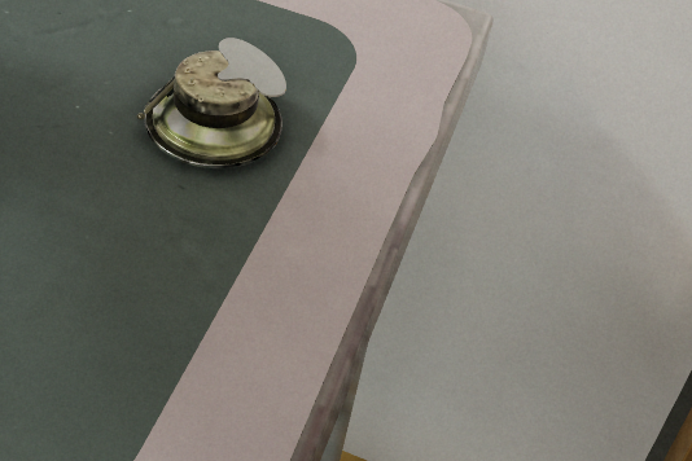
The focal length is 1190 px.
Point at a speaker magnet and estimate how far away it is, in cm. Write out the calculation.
Location: (217, 119)
Edge pixels: (168, 81), (256, 160)
Size in pixels = √((256 − 168)² + (160 − 81)²) = 118 px
Actual size ≈ 5.6 cm
Depth = focal length × actual size / size in pixels = 1190 × 5.6 / 118 = 56.5 cm
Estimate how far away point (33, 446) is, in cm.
41.5
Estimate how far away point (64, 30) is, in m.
0.589
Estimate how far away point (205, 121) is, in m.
0.533
